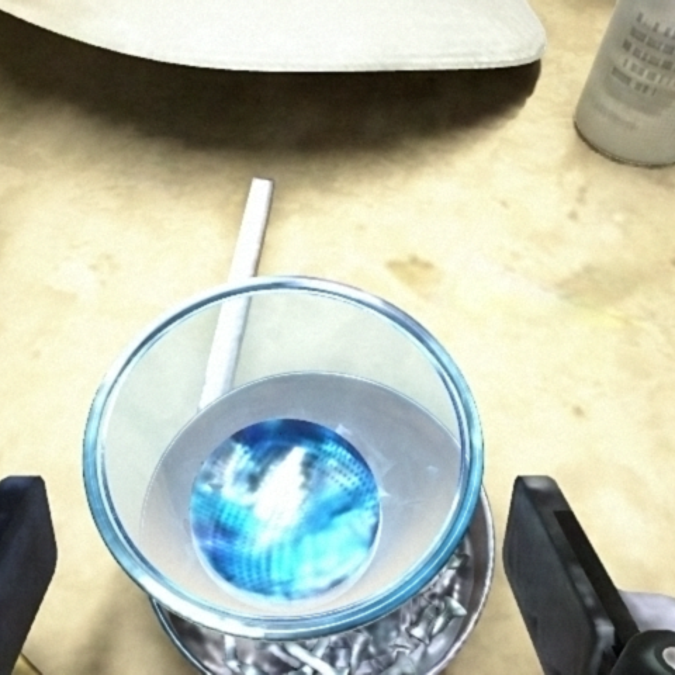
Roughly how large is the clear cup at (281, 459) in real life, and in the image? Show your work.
Physical size: about 7.9 cm
Opposite edges: (82, 459), (483, 459)
Size in pixels = 483 - 82 = 401 px
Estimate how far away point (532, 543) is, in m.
0.120
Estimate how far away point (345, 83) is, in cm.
32.2
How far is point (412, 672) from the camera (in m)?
0.162
